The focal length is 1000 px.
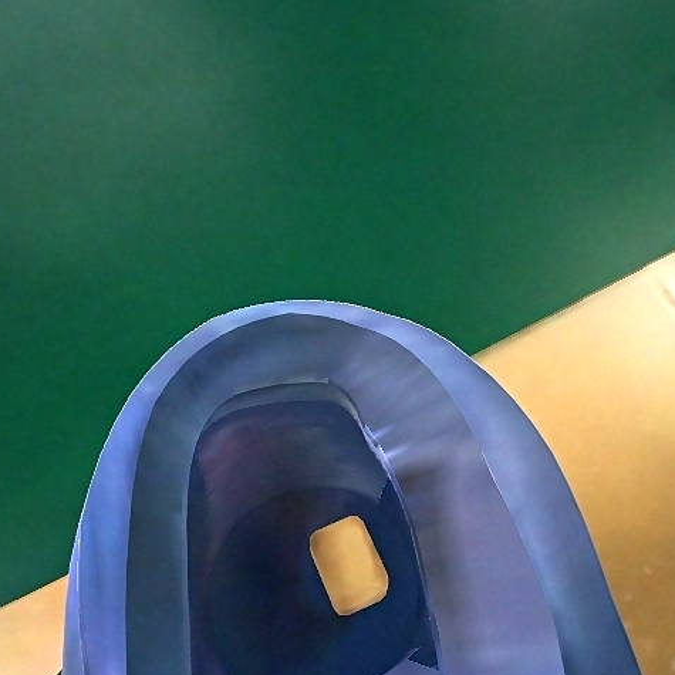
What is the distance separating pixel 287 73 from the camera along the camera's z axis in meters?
0.54

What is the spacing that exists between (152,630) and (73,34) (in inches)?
20.51

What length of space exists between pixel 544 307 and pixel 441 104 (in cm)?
13.5

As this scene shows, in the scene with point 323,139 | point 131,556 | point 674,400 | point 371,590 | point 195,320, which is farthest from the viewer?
point 323,139

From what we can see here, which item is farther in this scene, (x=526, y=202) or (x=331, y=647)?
(x=526, y=202)

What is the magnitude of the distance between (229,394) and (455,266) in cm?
35.3

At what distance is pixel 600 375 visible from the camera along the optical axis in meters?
0.41

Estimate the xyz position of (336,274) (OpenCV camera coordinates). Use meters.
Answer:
(-0.001, -0.029, 0.462)

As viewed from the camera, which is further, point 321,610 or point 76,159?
point 76,159

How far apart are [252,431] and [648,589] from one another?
259mm

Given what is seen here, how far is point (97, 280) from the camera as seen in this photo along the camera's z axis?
0.47m

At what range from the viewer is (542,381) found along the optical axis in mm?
413

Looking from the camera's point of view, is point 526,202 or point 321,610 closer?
point 321,610

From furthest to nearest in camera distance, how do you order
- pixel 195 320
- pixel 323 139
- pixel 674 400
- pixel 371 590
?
pixel 323 139
pixel 195 320
pixel 674 400
pixel 371 590

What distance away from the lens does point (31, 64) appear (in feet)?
1.80

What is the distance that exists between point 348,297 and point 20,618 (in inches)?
7.50

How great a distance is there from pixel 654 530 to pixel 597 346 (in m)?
0.08

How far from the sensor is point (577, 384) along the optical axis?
41.2cm

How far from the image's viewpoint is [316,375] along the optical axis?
11.6 cm

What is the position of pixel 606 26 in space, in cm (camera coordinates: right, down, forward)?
(14.7, -17.0, 54.2)

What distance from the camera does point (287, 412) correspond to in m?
0.15

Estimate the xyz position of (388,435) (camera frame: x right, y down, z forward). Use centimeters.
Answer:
(0.6, 1.1, 10.9)

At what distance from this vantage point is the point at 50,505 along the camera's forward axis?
1.336 ft
